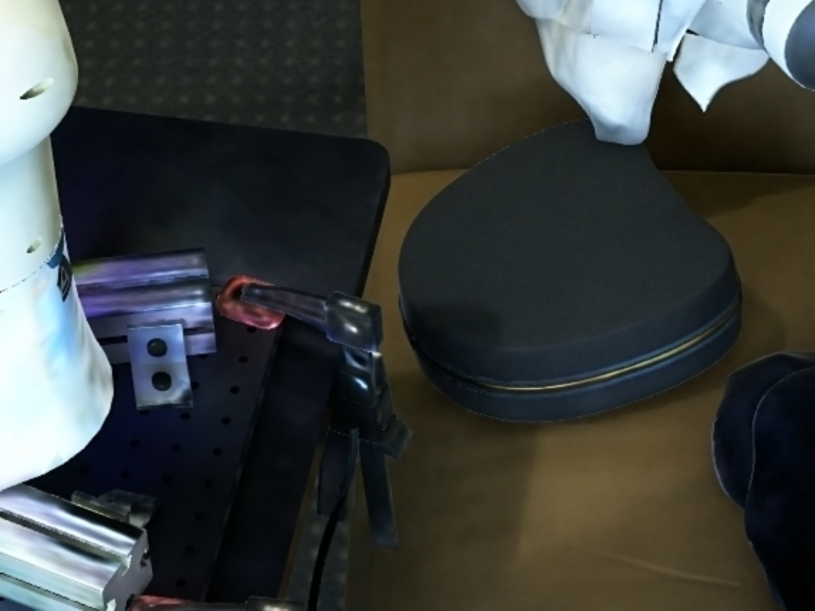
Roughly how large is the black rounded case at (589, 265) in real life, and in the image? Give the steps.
Real span ~ 22.9 cm
Endpoints: (409, 341), (704, 218)
Span in pixels = sqrt((704 - 409)**2 + (341 - 218)**2) = 320 px
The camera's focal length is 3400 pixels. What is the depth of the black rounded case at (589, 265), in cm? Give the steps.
Distance from the camera = focal length * real span / span in pixels = 3400 * 22.9 / 320 = 243.3 cm
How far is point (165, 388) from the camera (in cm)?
207.7
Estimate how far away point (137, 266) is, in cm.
209.8
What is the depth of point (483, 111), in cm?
261.6
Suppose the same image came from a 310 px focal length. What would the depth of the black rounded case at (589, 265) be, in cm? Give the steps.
Distance from the camera = focal length * real span / span in pixels = 310 * 22.9 / 320 = 22.2 cm
